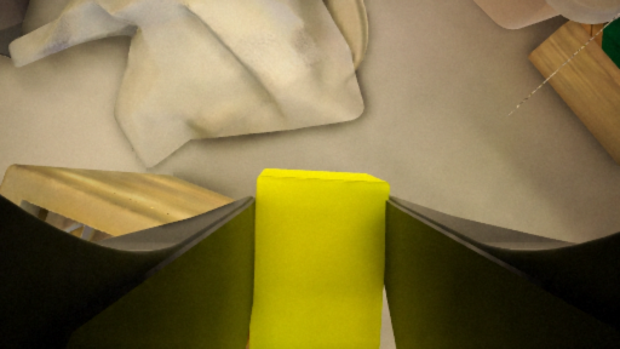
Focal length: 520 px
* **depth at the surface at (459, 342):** 7 cm
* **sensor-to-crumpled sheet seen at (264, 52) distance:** 30 cm
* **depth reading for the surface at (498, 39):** 30 cm
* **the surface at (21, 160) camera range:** 34 cm
